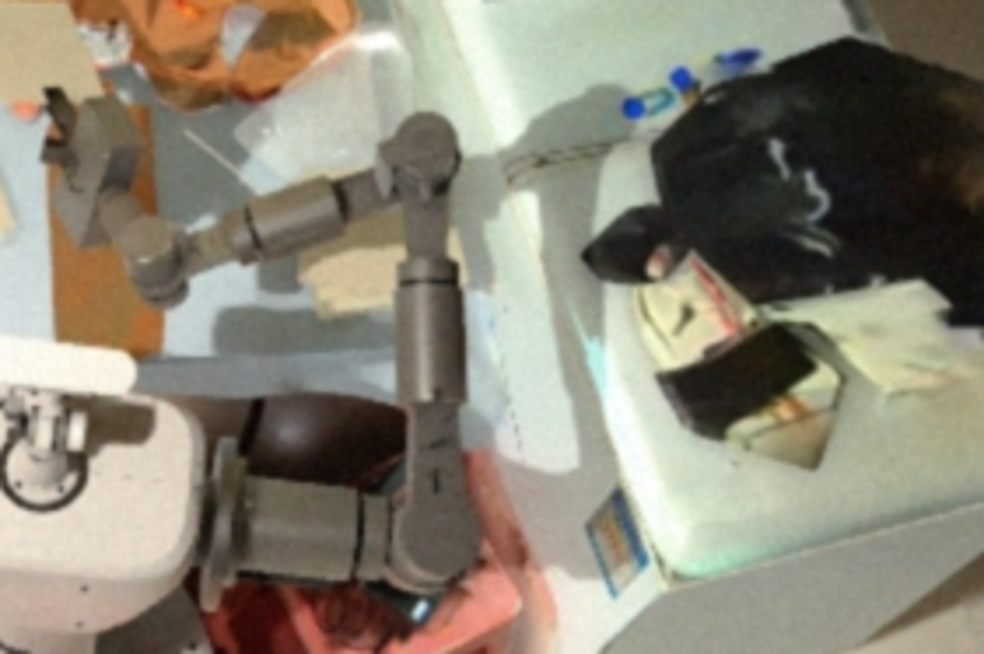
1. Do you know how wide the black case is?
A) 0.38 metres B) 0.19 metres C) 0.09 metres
B
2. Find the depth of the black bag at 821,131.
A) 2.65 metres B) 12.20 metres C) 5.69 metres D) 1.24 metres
A
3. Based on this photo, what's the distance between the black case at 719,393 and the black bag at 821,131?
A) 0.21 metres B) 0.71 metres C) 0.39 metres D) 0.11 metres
C
